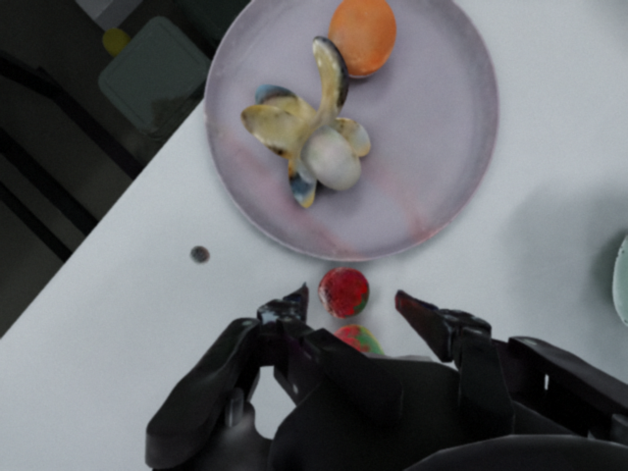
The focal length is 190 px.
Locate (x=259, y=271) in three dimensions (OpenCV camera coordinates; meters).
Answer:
(-0.057, 0.038, 0.204)

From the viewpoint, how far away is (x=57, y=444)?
0.708 feet

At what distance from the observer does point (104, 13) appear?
724 mm

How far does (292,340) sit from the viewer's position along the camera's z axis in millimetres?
82

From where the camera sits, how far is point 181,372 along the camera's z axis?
0.688 feet

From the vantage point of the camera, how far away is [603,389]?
0.062 meters

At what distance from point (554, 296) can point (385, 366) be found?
251 mm

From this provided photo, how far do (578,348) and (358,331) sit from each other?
0.762 ft

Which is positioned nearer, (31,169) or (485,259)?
(485,259)

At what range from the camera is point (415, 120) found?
19.1cm

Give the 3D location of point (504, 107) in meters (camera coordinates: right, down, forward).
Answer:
(0.189, -0.127, 0.193)

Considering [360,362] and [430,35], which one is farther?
[430,35]

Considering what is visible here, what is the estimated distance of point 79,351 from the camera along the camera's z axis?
0.695ft

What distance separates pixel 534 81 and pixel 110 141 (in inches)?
46.49

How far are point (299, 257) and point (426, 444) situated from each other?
0.164 metres

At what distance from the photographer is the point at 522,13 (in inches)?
7.48

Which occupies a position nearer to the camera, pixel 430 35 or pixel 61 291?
pixel 430 35
